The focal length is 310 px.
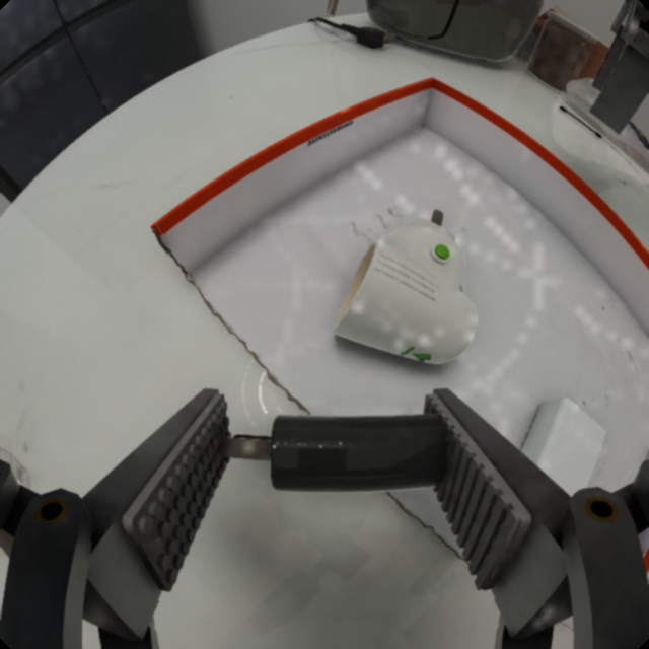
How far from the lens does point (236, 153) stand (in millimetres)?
200

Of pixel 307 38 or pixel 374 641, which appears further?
pixel 307 38

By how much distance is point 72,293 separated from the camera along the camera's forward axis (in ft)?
0.531

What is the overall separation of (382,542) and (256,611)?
75 mm

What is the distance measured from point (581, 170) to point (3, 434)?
553 millimetres

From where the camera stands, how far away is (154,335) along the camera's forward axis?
153mm

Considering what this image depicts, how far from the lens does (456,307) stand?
0.112 m

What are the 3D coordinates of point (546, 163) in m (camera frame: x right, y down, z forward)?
(0.152, -0.110, 0.155)

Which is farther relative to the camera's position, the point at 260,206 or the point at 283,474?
the point at 260,206

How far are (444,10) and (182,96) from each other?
326 mm

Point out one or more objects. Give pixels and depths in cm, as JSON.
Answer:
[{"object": "black charger", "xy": [411, 443], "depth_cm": 6.8}, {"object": "white repellent heater", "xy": [385, 309], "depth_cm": 10.8}]

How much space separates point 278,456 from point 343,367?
83 mm

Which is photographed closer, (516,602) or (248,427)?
(516,602)

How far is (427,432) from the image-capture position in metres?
0.069

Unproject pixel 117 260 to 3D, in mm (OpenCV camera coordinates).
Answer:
(-136, -42, 170)

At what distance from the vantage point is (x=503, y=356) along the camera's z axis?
0.488 feet

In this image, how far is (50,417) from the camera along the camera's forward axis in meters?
0.134

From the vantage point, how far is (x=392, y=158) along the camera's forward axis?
19.6cm
